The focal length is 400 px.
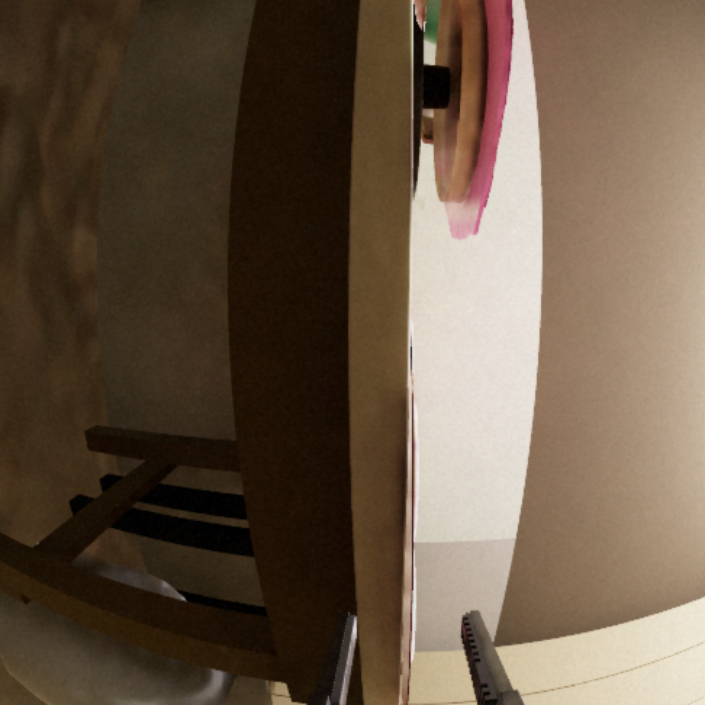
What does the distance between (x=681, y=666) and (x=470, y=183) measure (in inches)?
59.38

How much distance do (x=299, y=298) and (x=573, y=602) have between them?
132.8cm

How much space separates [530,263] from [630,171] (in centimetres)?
38.9

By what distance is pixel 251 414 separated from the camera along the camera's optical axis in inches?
9.74

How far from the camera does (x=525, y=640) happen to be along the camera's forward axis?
1003 millimetres

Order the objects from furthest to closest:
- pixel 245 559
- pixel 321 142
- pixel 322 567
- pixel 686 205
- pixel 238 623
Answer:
pixel 245 559 → pixel 686 205 → pixel 238 623 → pixel 322 567 → pixel 321 142

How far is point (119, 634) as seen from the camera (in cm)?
34.8

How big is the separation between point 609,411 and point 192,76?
1.414m

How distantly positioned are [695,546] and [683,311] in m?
0.853

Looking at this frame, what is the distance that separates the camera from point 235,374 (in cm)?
24.4

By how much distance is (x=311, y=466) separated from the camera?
0.249m

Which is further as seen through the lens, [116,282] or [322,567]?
[116,282]

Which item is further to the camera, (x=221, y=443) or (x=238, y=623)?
(x=221, y=443)

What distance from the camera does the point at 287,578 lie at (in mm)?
268

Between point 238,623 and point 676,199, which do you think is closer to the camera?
point 238,623

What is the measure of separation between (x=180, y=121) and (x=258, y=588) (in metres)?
1.334

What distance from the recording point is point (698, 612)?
834 millimetres

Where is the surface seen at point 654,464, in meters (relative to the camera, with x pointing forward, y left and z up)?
(0.865, -0.845, -0.328)

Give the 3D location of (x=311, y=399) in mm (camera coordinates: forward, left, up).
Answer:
(241, 25, -29)

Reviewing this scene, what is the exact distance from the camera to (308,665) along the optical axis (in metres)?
0.286

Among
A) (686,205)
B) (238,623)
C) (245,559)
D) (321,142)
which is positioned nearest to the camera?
(321,142)

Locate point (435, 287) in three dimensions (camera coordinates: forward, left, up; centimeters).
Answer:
(86.0, -18.4, 14.3)

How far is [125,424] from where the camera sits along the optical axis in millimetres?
1008
